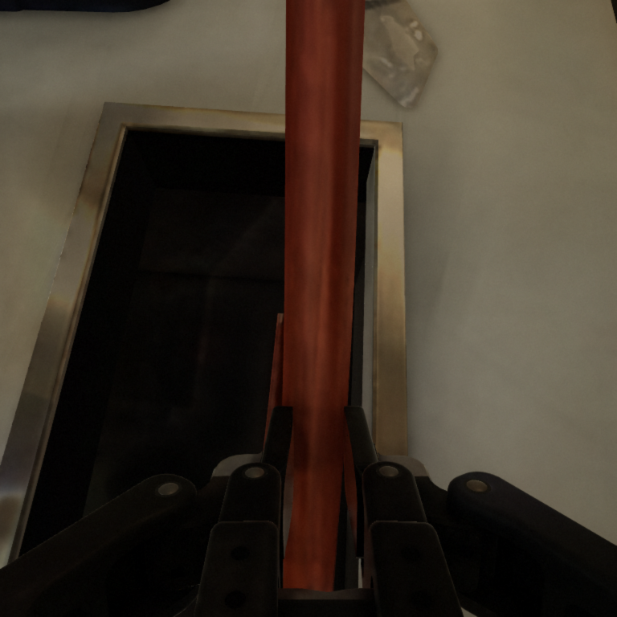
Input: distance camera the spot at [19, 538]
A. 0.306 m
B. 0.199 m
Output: B
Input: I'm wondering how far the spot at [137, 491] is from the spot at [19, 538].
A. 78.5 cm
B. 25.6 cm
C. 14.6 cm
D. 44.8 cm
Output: C
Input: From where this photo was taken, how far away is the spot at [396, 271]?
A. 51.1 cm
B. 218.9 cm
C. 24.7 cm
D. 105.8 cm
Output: C
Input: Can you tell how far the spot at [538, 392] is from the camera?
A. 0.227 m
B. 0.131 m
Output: A
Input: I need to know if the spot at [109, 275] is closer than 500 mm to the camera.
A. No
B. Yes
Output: B
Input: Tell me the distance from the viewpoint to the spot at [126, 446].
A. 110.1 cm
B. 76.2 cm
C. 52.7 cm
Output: C
